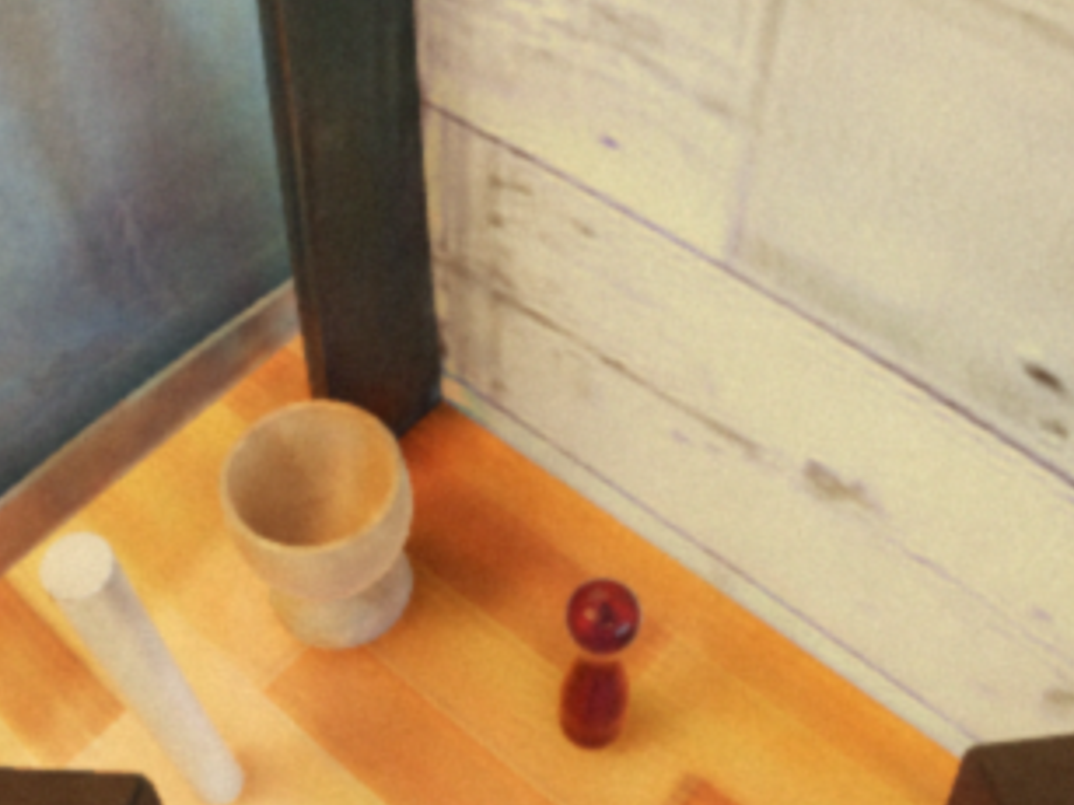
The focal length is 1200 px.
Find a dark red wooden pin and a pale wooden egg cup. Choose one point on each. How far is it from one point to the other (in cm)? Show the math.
Dark red wooden pin: at (617, 610), depth ≈ 25.6 cm
Pale wooden egg cup: at (302, 519), depth ≈ 32.2 cm
Offset in the image plane ≈ 8.2 cm
Depth offset = 32.2 - 25.6 = 6.6 cm
Distance = √(offset in the image plane² + depth offset²) = √(8.2² + 6.6²) = 10.5 cm
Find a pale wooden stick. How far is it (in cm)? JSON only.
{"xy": [152, 670], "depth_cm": 23.6}
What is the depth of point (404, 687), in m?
0.32
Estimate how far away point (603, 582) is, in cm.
26.1
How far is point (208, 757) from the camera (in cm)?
27.6
